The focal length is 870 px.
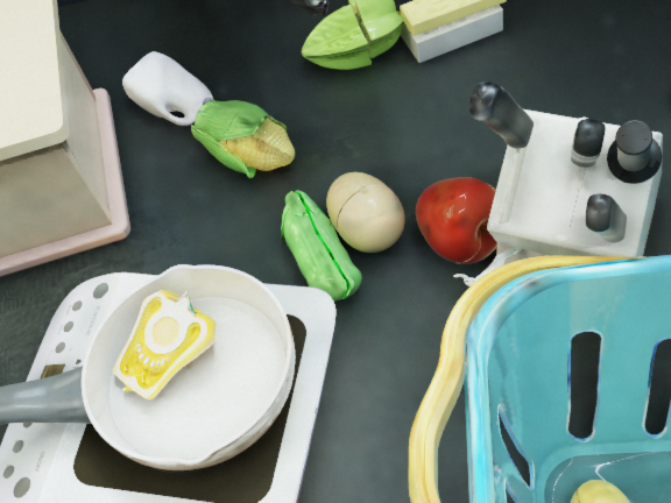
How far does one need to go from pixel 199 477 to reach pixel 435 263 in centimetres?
19.8

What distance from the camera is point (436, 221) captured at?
518mm

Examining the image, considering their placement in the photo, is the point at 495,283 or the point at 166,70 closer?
the point at 495,283

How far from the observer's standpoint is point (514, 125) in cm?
39.4

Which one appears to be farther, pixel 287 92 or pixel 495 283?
pixel 287 92

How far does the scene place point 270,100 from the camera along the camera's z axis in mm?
662

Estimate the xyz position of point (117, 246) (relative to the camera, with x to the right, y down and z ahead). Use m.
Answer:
(-0.150, -0.004, 0.605)

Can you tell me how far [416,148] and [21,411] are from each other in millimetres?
309

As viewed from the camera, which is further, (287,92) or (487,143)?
(287,92)

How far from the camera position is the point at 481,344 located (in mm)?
371

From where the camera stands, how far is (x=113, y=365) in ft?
1.634

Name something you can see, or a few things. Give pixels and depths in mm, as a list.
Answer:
- teal basket [493, 349]: 379 mm
- toy sharpening steel [631, 141]: 365 mm
- toy knife [508, 120]: 387 mm

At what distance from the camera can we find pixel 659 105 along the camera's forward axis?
0.599 meters

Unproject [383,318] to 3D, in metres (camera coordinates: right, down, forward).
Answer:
(0.030, 0.041, 0.539)

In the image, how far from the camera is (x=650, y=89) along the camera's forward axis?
1.998 ft

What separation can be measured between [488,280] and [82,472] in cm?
24.6

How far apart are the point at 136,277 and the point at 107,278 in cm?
2.0

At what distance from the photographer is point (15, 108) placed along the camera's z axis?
1.752ft
